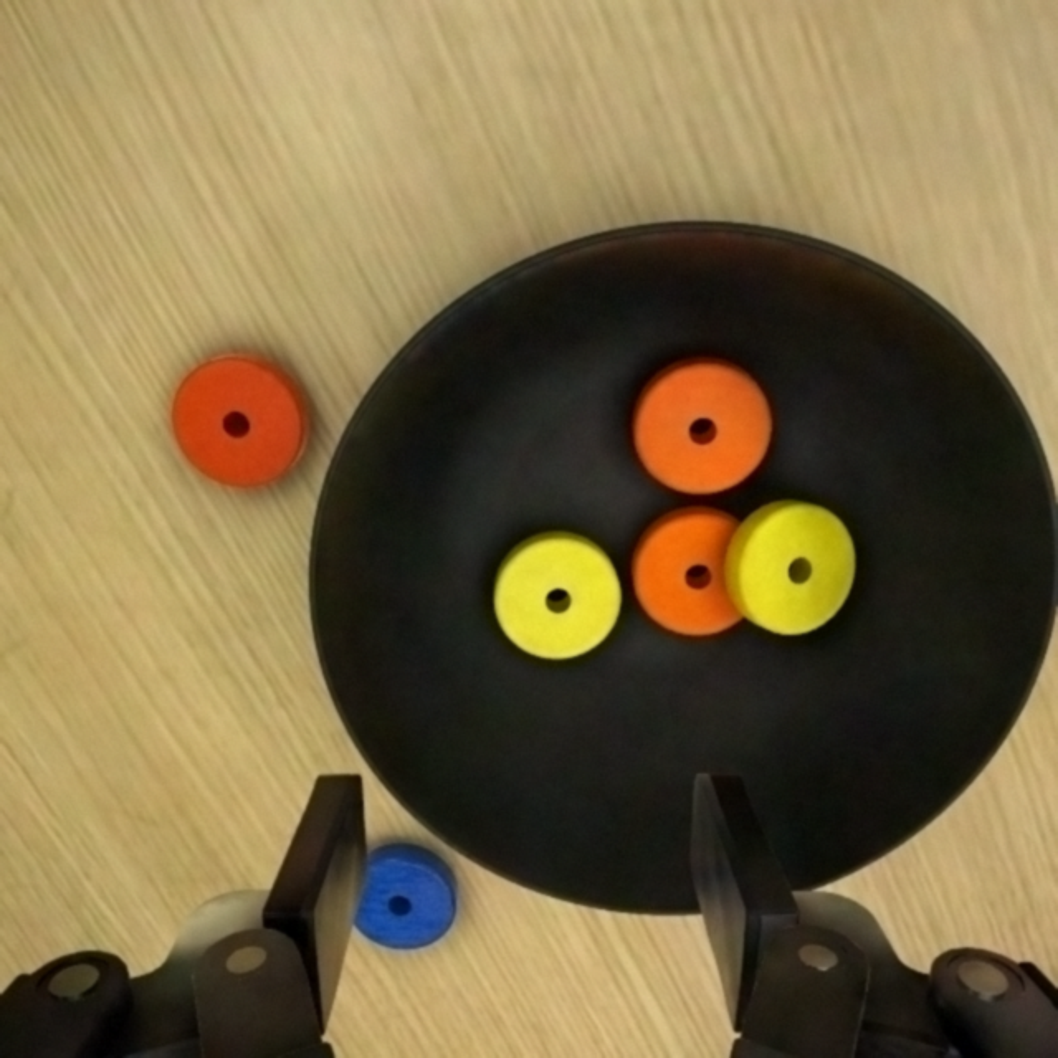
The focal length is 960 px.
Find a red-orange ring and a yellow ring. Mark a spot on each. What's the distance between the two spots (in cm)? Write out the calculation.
Red-orange ring: at (200, 395), depth ≈ 26.8 cm
Yellow ring: at (584, 604), depth ≈ 27.8 cm
Difference in the image plane ≈ 12.3 cm
Depth difference = 27.8 − 26.8 = 1.0 cm
Distance = √(difference in the image plane² + depth difference²) = √(12.3² + 1.0²) = 12.3 cm
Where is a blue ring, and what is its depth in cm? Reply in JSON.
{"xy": [424, 900], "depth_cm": 32.0}
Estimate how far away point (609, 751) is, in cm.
28.9
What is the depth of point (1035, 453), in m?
0.204
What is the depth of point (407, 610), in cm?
27.0
